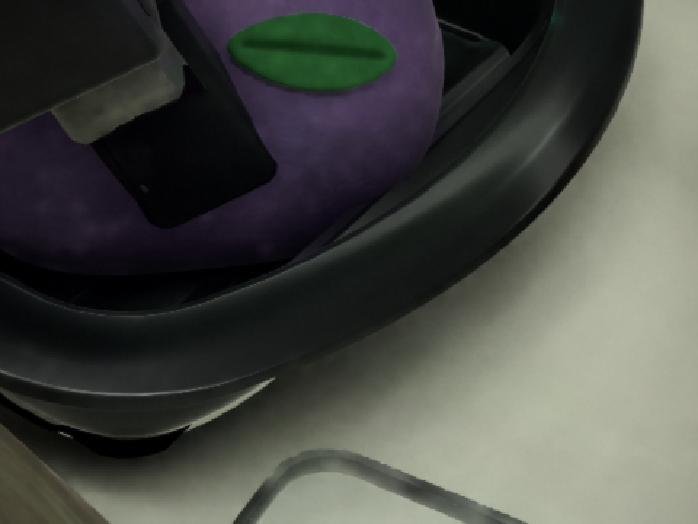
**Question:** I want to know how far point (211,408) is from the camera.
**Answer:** 30.5 cm

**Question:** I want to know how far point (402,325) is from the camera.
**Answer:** 33.1 cm

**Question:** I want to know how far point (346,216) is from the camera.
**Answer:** 31.4 cm

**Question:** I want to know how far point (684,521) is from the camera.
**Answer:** 30.2 cm

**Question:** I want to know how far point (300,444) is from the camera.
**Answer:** 31.0 cm

